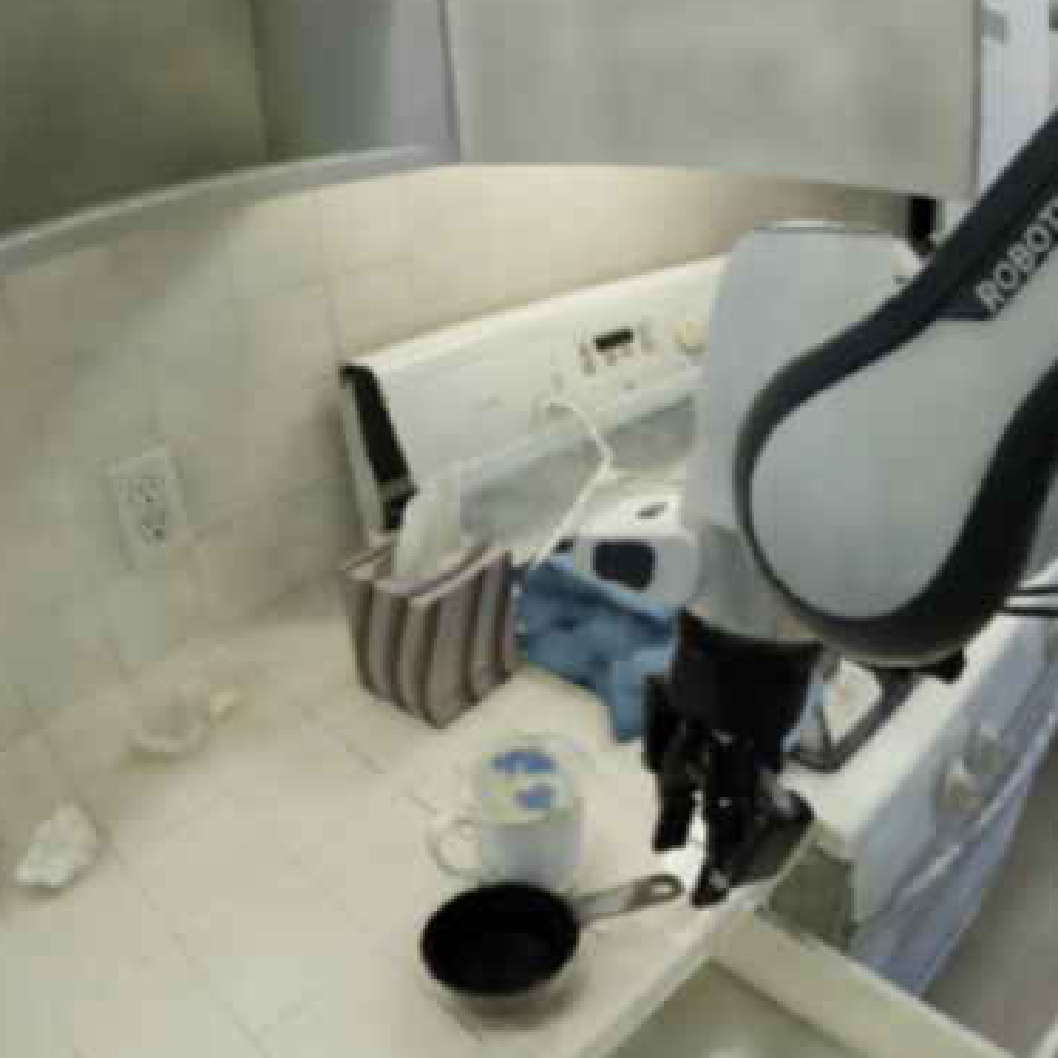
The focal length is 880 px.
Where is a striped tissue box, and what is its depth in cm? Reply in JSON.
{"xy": [455, 662], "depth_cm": 74.4}
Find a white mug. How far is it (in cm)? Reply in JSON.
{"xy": [523, 798], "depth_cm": 62.6}
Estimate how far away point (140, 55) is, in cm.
59.7
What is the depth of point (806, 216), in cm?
140.6
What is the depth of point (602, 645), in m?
0.771
